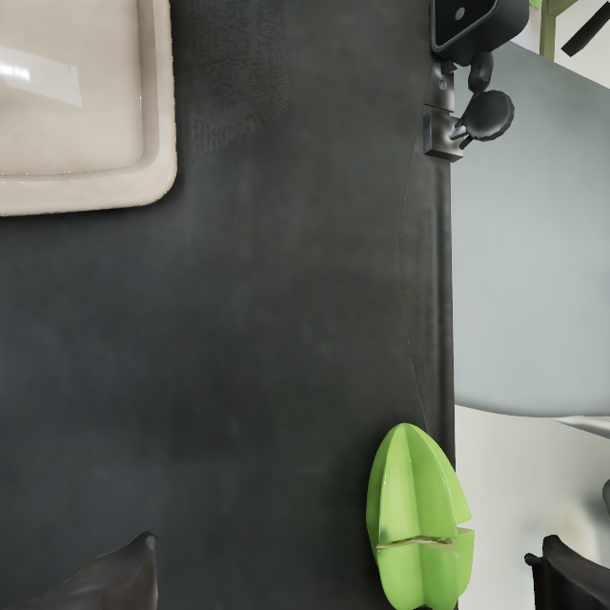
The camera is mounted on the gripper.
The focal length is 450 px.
### What distance is point (x=74, y=545) from the camera at in centimetres? Digits only.
17.2

### What is the distance between point (x=557, y=559) and point (x=74, y=545), measured point to point in centimetres? Digits only.
17.1

### Which is at less depth: point (x=336, y=137) or point (x=557, y=559)?
point (x=557, y=559)

### Roughly how far is point (x=315, y=229) from point (x=196, y=28) in the actual scene in centimetres? Digits only.
10.9

### Would you say point (x=315, y=229) lies more than 10 cm from where the camera is? (Y/N)
Y

### Point (x=105, y=363) and point (x=196, y=28): which one is nearer to the camera?
point (x=105, y=363)

### Find the depth of point (x=360, y=604). (in centimetres) Digits only.
21.4

### I need the actual distance from point (x=105, y=363) to point (x=360, y=604), not the on-screen one. (in centimetres) Digits only.
16.4

